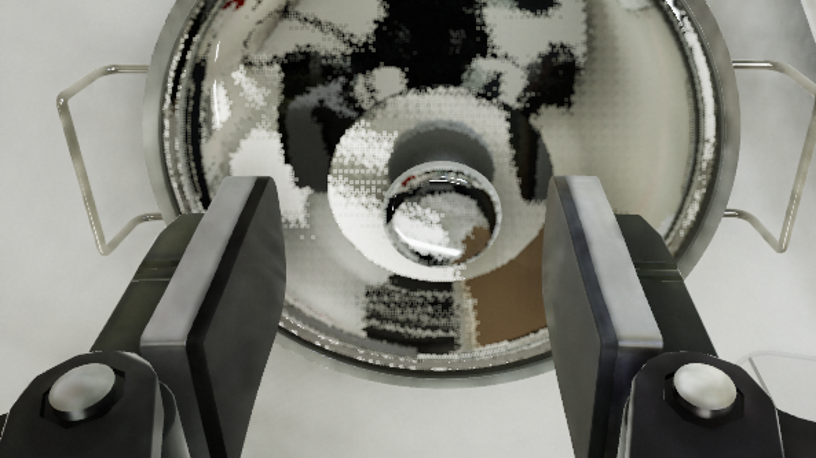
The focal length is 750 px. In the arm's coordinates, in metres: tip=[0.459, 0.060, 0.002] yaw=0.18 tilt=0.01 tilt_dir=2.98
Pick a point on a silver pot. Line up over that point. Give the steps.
Silver pot: pixel (729, 162)
Where the gripper would land: (415, 192)
Error right in the picture ≈ 0.052 m
Error up in the picture ≈ 0.002 m
Picture right, in the arm's axes = (cos(yaw), sin(yaw)) = (cos(0.18), sin(0.18)) = (0.984, 0.179)
Picture up, in the arm's axes = (-sin(yaw), cos(yaw)) = (-0.179, 0.984)
Move = error right × picture right + error up × picture up = 0.052 × (0.984, 0.179) + 0.002 × (-0.179, 0.984) = (0.051, 0.011) m
Goal = tip + move = (0.459, 0.060) + (0.051, 0.011) = (0.510, 0.071) m
Length of the move = √(0.051² + 0.011²) = 0.052 m
Already lined up (within 0.02 m)? 0.052 ≥ 0.02, so no
